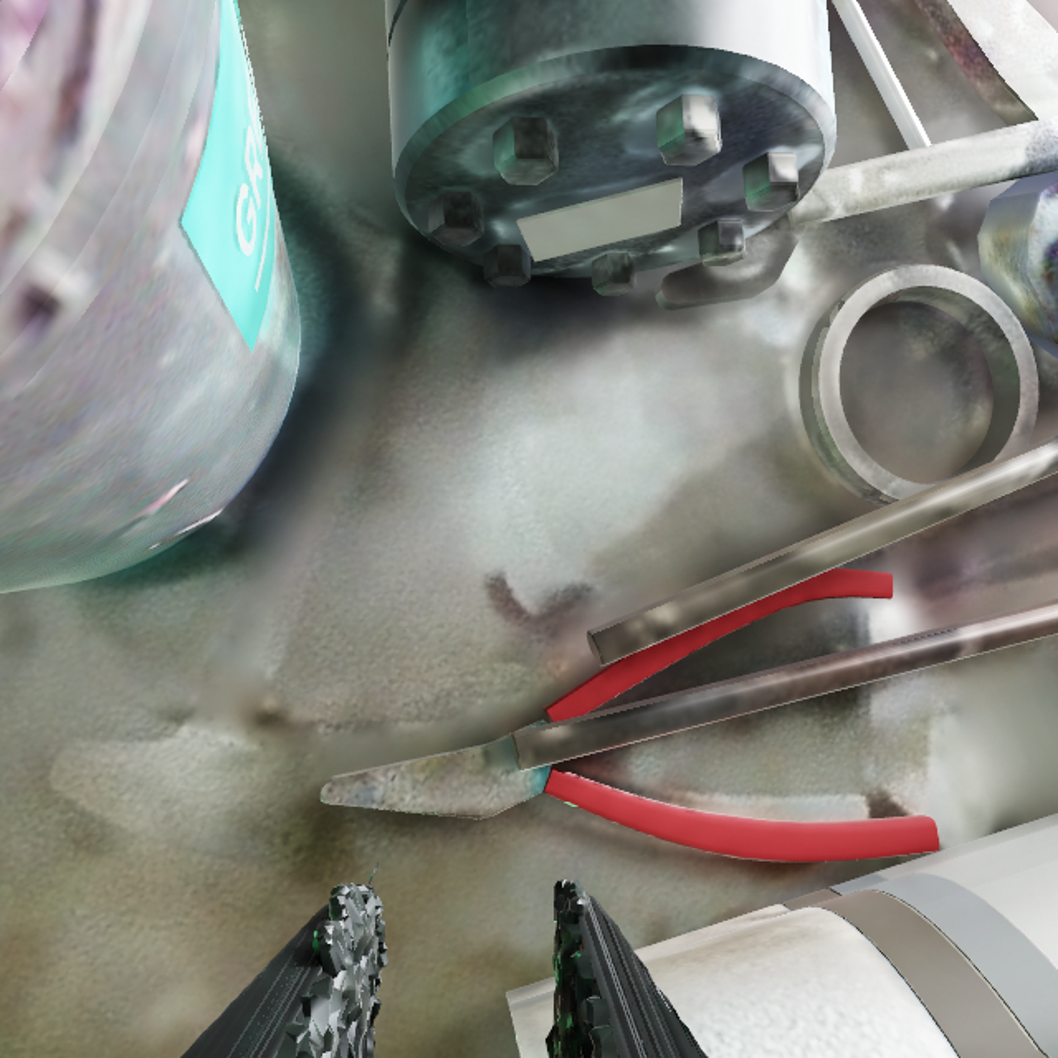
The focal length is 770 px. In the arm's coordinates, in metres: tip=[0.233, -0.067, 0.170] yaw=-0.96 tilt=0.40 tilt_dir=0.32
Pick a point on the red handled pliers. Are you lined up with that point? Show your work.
Red handled pliers: at (428, 789)
Where the gripper would land: (439, 762)
Gap right in the picture ≈ -0.002 m
Gap up in the picture ≈ -0.006 m
Picture right, in the arm's axes = (cos(yaw), sin(yaw)) = (cos(-0.96), sin(-0.96)) = (0.574, -0.819)
Picture up, in the arm's axes = (-sin(yaw), cos(yaw)) = (0.819, 0.574)
Move = gap right * picture right + gap up * picture up = -0.002 * (0.574, -0.819) + (-0.006) * (0.819, 0.574) = (-0.006, -0.002) m
Target = tip + move = (0.233, -0.067) + (-0.006, -0.002) = (0.227, -0.069) m
Distance to move = sqrt((-0.006)^2 + (-0.002)^2) = 0.006 m
Lined up (within 0.02 m)? 0.006 < 0.02, so yes
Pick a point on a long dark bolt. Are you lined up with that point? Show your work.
Long dark bolt: at (834, 671)
Where the gripper would land: (439, 762)
Gap right in the picture ≈ 0.092 m
Gap up in the picture ≈ 0.021 m
Picture right, in the arm's axes = (cos(yaw), sin(yaw)) = (cos(-0.96), sin(-0.96)) = (0.574, -0.819)
Picture up, in the arm's axes = (-sin(yaw), cos(yaw)) = (0.819, 0.574)
Move = gap right * picture right + gap up * picture up = 0.092 * (0.574, -0.819) + 0.021 * (0.819, 0.574) = (0.070, -0.063) m
Target = tip + move = (0.233, -0.067) + (0.070, -0.063) = (0.303, -0.130) m
Distance to move = sqrt(0.070^2 + (-0.063)^2) = 0.094 m
Lined up (within 0.02 m)? 0.094 >= 0.02, so no
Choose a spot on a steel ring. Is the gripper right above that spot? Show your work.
Steel ring: at (954, 291)
Where the gripper would land: (439, 762)
Gap right in the picture ≈ 0.126 m
Gap up in the picture ≈ 0.117 m
Picture right, in the arm's axes = (cos(yaw), sin(yaw)) = (cos(-0.96), sin(-0.96)) = (0.574, -0.819)
Picture up, in the arm's axes = (-sin(yaw), cos(yaw)) = (0.819, 0.574)
Move = gap right * picture right + gap up * picture up = 0.126 * (0.574, -0.819) + 0.117 * (0.819, 0.574) = (0.168, -0.036) m
Target = tip + move = (0.233, -0.067) + (0.168, -0.036) = (0.401, -0.103) m
Distance to move = sqrt(0.168^2 + (-0.036)^2) = 0.172 m
Lined up (within 0.02 m)? 0.172 >= 0.02, so no
